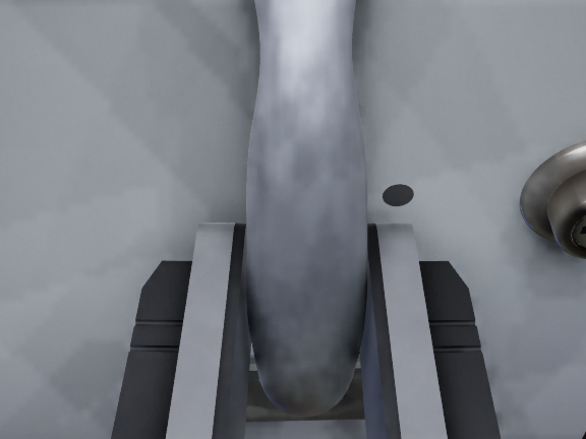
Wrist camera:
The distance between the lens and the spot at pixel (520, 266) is 140 millimeters.
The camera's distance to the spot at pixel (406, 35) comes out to 105 millimeters.
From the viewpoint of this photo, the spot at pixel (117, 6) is 101 millimeters away.
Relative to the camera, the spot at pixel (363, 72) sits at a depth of 109 millimeters.
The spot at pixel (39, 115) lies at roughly 113 millimeters from the camera.
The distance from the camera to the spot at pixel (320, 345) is 108 millimeters.
